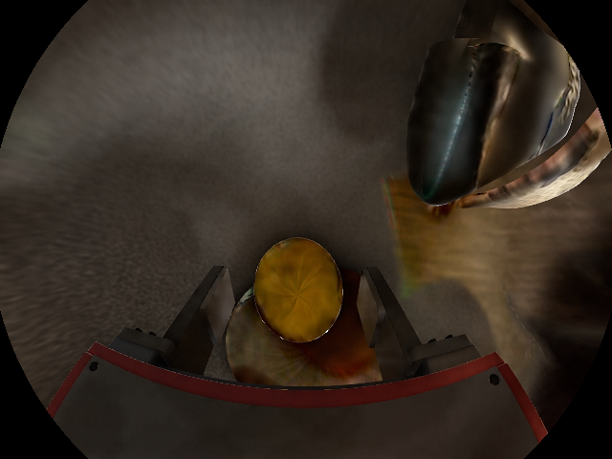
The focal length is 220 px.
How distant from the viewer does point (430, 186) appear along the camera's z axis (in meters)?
0.093

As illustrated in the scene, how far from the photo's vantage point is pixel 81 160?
76 millimetres

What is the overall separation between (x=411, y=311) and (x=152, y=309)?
0.215m

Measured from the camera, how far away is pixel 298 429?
0.036 metres

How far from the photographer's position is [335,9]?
0.251 ft

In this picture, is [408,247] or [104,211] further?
[408,247]

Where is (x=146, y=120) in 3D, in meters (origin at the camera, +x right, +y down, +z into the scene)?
(-0.100, -0.068, 0.099)

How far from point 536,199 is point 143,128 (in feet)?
0.726

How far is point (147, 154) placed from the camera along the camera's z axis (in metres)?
0.113

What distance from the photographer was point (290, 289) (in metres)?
0.144

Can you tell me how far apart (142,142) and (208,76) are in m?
0.060

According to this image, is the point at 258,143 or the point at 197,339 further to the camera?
the point at 258,143

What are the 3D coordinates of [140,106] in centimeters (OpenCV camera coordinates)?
(-10.0, -7.4, 8.9)

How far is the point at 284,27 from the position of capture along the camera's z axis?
3.42 inches

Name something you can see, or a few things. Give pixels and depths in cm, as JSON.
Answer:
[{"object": "round lid", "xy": [309, 297], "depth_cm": 14.5}]

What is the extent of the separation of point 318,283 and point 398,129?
12.3 centimetres

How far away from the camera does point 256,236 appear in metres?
0.161
